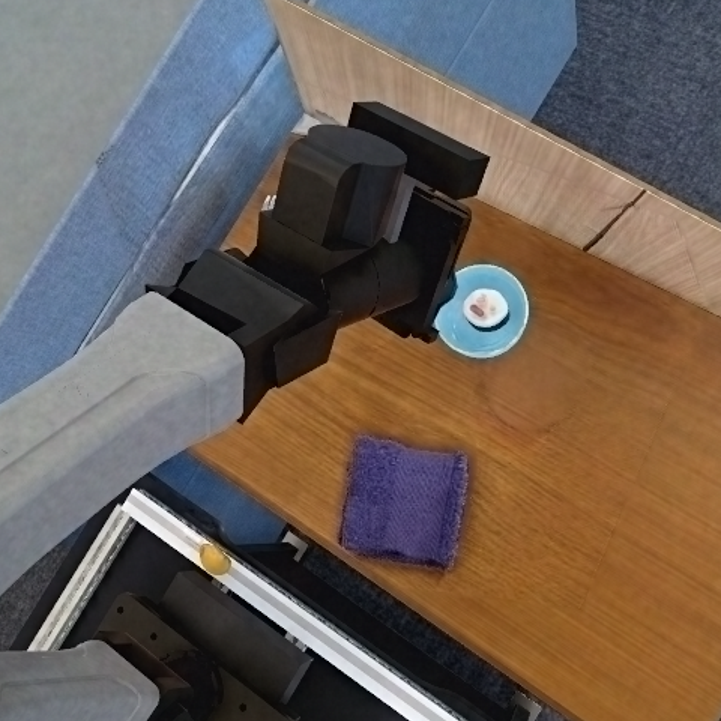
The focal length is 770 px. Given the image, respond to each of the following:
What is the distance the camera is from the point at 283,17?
1.950 feet

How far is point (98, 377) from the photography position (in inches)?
13.43

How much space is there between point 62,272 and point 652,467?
555mm

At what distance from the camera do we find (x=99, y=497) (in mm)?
344

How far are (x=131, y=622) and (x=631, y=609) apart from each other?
42.4 cm

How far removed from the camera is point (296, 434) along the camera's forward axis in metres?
0.724

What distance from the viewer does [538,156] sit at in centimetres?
56.1

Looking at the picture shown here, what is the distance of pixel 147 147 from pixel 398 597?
1.566 feet

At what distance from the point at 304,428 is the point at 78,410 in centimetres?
40.4

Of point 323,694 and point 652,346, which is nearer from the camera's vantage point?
point 652,346

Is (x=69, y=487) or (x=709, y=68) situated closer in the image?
(x=69, y=487)

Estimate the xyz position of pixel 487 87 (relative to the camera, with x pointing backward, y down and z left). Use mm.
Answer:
(-1245, -440, -205)

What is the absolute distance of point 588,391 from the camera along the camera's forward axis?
659mm

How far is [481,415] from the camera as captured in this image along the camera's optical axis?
0.680 metres

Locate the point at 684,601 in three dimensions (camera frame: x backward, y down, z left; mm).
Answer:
(-605, 193, -259)

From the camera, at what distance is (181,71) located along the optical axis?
2.397 ft

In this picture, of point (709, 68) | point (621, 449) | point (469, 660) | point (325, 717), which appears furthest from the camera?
point (709, 68)
